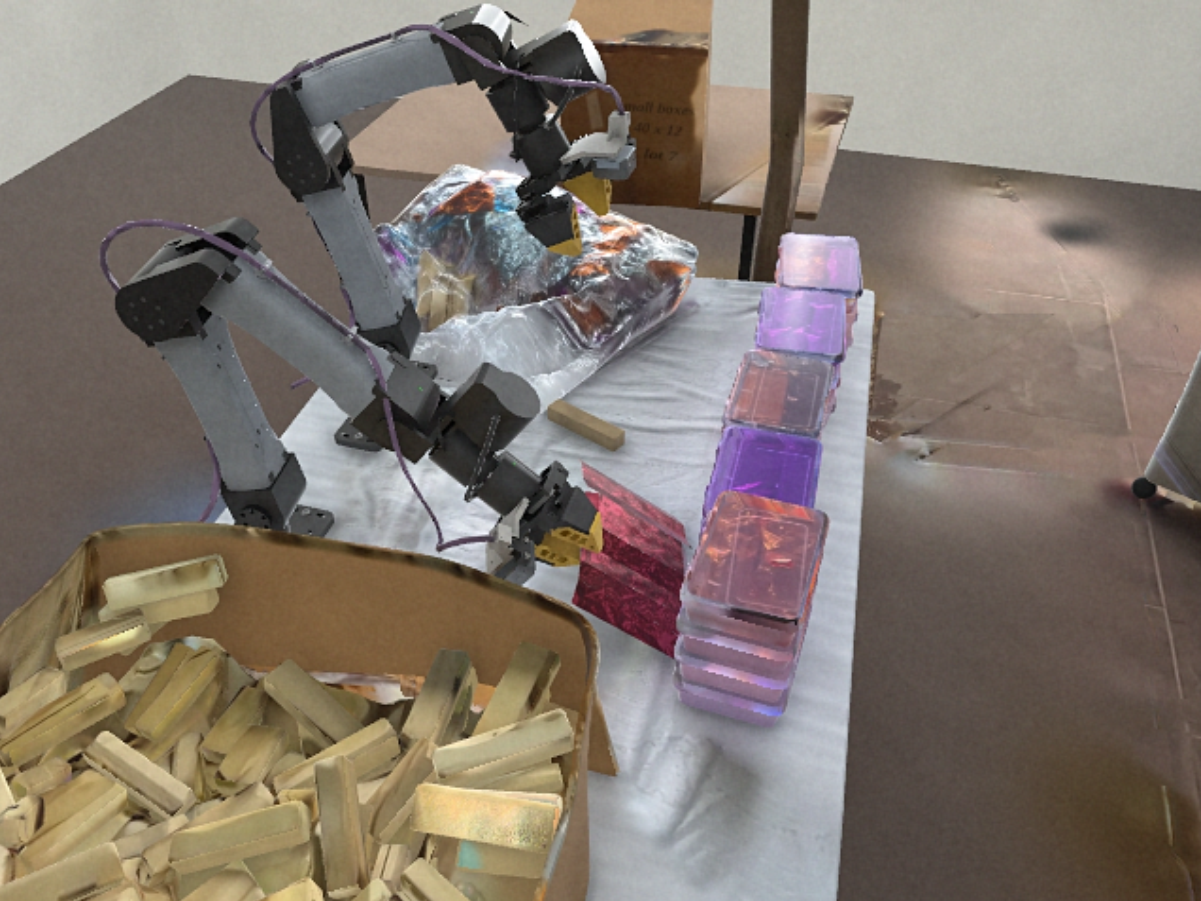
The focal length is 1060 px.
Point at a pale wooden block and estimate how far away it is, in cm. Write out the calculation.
Pixel: (452, 767)
Edges: (436, 772), (571, 727)
Size in pixels = sqrt((571 - 436)^2 + (772 - 727)^2) = 142 px
Physical size: about 11.3 cm
Distance from the camera = focal length * physical size / size in pixels = 1060 * 11.3 / 142 = 84.4 cm
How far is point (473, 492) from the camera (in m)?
1.091
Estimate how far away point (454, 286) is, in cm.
164.1
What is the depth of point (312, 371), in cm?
102.6
